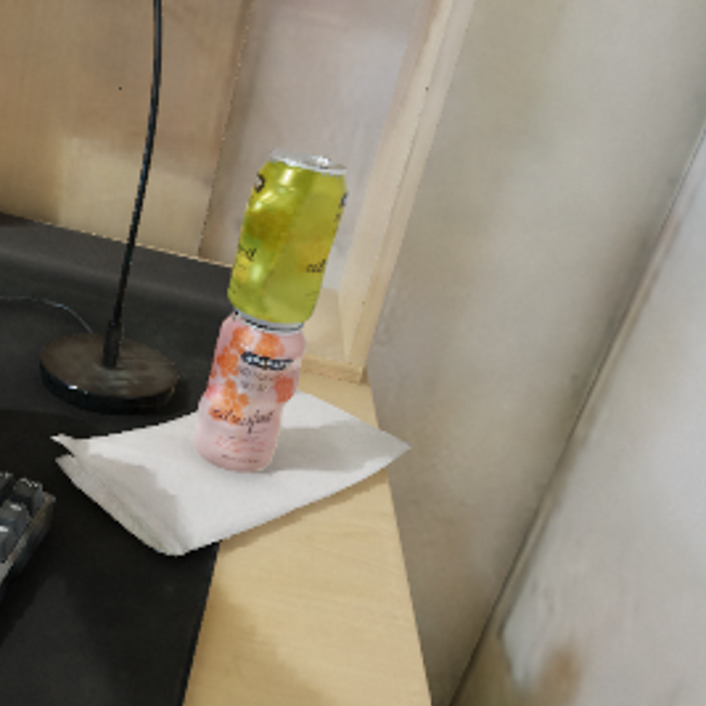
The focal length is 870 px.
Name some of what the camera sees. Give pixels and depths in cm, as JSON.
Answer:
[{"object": "black gooseneck desk lamp", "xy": [88, 360], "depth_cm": 72.1}, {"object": "white folded paper", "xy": [175, 509], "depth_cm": 58.1}, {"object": "yellow soda can", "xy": [305, 207], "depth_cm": 57.7}, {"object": "pink soda can", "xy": [255, 384], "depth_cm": 62.5}]

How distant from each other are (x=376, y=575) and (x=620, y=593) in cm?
52.4

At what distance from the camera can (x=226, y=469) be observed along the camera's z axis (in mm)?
650

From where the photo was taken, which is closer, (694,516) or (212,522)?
(212,522)

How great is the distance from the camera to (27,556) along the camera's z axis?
0.490 metres

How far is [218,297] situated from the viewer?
3.146 feet

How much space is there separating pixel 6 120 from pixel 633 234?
31.26 inches

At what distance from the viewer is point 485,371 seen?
1.221 m

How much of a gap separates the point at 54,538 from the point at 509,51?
80.8 cm

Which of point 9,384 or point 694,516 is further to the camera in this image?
point 694,516

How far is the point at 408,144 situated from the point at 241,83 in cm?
32.5

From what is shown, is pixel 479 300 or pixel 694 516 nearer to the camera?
pixel 694 516

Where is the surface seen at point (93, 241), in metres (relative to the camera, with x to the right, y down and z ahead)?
(-0.326, -0.139, 1.033)

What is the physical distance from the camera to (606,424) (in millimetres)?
1170

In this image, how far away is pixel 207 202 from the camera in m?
1.069

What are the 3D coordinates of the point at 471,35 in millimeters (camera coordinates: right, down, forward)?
(129, -375, 1060)

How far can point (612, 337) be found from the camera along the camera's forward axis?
1.214 m

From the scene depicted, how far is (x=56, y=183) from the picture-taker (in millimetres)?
1046
